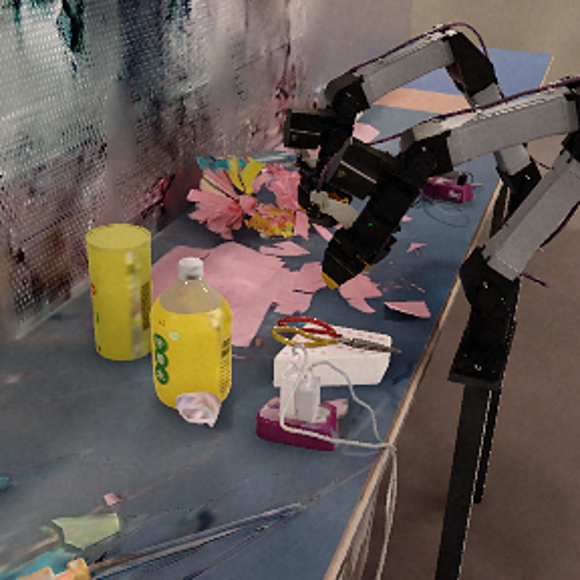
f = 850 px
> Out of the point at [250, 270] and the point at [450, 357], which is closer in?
the point at [250, 270]
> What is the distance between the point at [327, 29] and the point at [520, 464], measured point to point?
1.38 metres
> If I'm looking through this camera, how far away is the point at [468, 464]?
1.41 metres
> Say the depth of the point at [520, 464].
2.25 metres
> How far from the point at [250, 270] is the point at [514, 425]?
1.20 metres
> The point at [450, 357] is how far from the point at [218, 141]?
1.20 metres
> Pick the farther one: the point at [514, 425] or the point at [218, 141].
the point at [514, 425]
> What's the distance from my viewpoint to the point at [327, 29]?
2.55 metres
